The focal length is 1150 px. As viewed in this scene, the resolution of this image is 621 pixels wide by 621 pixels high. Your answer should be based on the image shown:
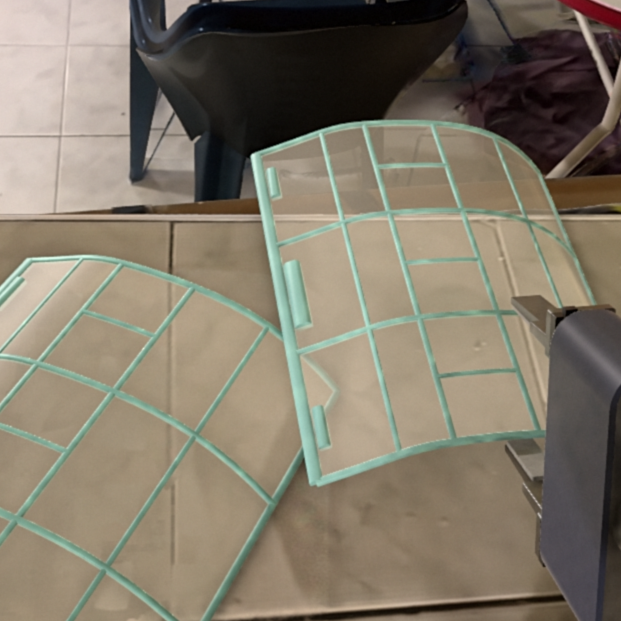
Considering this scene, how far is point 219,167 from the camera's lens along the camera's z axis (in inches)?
86.69

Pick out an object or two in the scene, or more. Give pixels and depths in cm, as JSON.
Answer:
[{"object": "dark blue chair", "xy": [240, 73], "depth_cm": 193.8}, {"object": "turquoise grid panel", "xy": [410, 330], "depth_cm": 76.6}]

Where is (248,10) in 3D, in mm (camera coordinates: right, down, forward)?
(-97, -467, 1773)

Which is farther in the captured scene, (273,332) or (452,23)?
(452,23)

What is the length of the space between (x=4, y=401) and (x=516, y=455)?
1.041 feet

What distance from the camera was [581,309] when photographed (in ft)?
1.999

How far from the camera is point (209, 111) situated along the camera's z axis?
2111 millimetres

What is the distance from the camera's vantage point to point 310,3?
94.37 inches

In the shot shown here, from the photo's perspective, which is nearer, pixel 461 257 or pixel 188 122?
pixel 461 257

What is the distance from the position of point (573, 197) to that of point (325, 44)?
0.621 m

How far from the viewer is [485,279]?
80.1 cm

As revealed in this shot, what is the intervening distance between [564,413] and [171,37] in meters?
1.410

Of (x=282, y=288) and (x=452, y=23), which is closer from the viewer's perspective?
(x=282, y=288)

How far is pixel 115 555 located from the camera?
26.72 inches

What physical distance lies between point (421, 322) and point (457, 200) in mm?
127

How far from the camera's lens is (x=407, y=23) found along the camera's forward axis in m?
1.805

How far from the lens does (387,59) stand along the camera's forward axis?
6.402 feet

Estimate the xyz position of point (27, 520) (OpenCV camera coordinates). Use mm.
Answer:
(-158, 117, 680)
